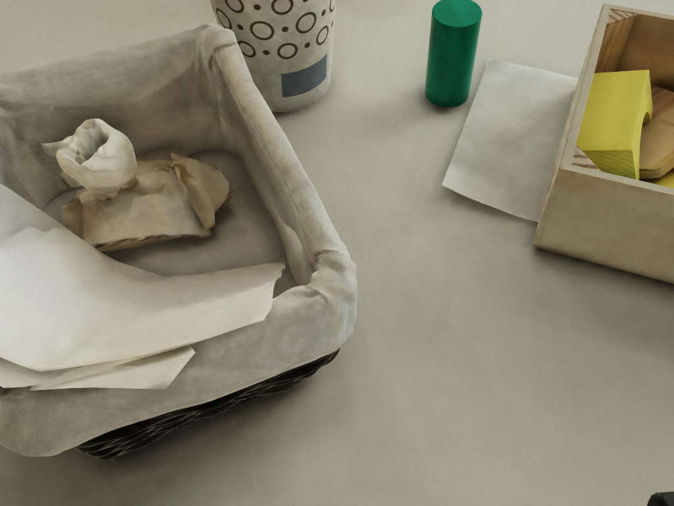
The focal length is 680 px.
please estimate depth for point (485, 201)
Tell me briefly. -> Along the camera's viewing axis, point (485, 201) is 378 millimetres out.
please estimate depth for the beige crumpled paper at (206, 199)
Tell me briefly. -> Along the camera's viewing axis, the beige crumpled paper at (206, 199) is 349 millimetres out.
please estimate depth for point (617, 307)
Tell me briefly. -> Along the camera's viewing axis, point (617, 307) is 343 millimetres out.
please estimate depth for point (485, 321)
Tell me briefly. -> Along the camera's viewing axis, point (485, 321) is 341 millimetres out.
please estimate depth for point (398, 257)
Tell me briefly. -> Along the camera's viewing axis, point (398, 257) is 365 millimetres out.
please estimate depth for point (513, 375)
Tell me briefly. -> Along the camera's viewing axis, point (513, 375) is 323 millimetres out.
